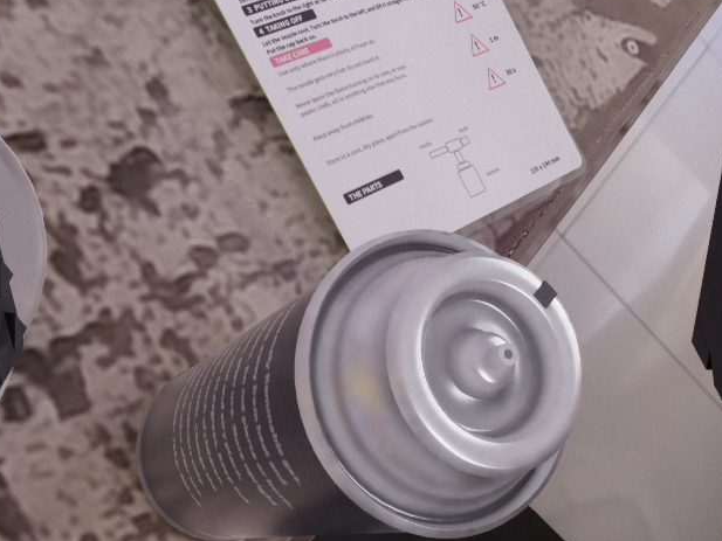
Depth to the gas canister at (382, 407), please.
It's 17.0 cm away.
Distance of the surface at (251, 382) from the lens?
Depth: 20.8 cm.
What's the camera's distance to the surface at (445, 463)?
The camera is 17.1 cm from the surface at (445, 463).
